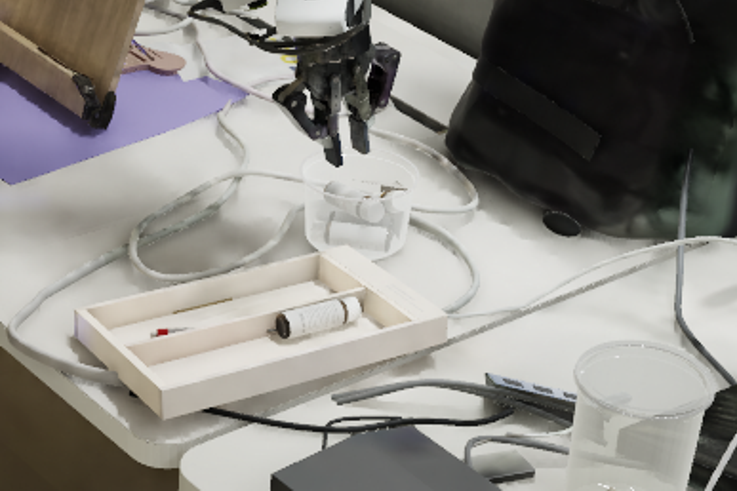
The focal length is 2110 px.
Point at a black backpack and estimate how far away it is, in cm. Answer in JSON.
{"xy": [591, 117], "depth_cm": 211.9}
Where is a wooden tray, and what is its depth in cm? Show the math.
Location: (242, 345)
Opposite edges: (107, 367), (418, 293)
Size in the image = √((418 − 107)² + (367 − 293)²) = 320 px
True size ≈ 29.1 cm
Distance from the camera = focal length × true size ÷ size in the image = 2110 × 29.1 ÷ 320 = 191.9 cm
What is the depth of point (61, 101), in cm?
226.4
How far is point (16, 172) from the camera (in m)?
2.152
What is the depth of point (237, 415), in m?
1.786
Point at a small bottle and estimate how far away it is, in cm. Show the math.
Location: (334, 316)
Opposite edges: (276, 327), (346, 310)
Size in the image = √((346 − 276)² + (327 − 310)²) = 72 px
True size ≈ 6.5 cm
Distance from the camera = focal length × true size ÷ size in the image = 2110 × 6.5 ÷ 72 = 190.5 cm
